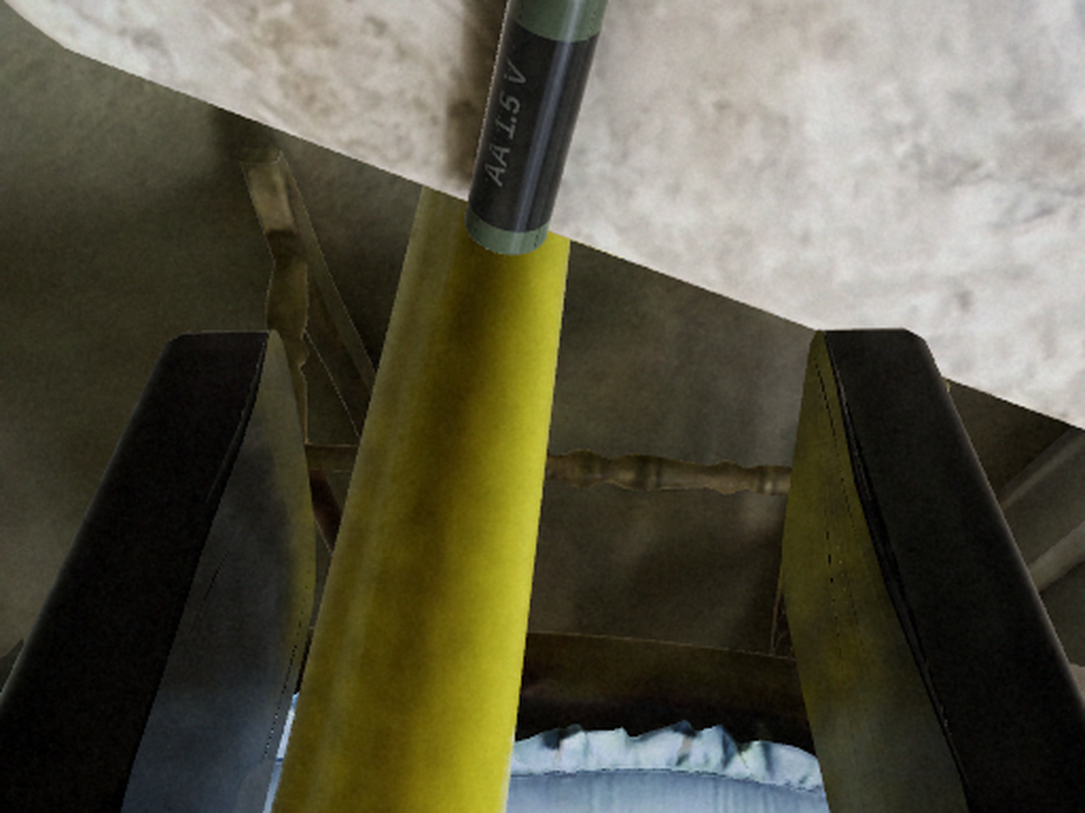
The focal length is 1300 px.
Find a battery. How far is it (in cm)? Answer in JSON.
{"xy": [532, 47], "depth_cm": 18.6}
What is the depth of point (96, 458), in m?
1.174
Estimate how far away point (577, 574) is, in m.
1.258
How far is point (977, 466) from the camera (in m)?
0.068
